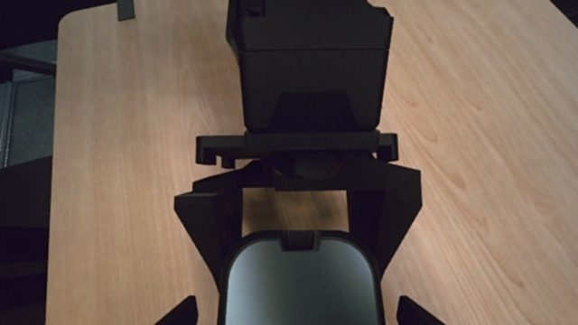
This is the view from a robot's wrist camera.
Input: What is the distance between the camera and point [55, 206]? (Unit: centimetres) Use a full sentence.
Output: In camera coordinates, point [55, 206] has a depth of 19.4 centimetres.
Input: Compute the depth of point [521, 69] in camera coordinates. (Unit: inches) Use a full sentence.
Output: The camera is separated from point [521, 69] by 9.6 inches.
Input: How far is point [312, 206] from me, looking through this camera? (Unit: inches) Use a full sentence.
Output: From where the picture was taken, point [312, 206] is about 7.7 inches away.
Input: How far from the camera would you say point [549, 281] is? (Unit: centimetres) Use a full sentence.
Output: Point [549, 281] has a depth from the camera of 17.6 centimetres.
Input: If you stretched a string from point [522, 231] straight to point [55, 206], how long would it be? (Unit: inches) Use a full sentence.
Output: A string stretched from point [522, 231] to point [55, 206] would measure 16.2 inches.
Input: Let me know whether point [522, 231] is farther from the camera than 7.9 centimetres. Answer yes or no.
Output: Yes
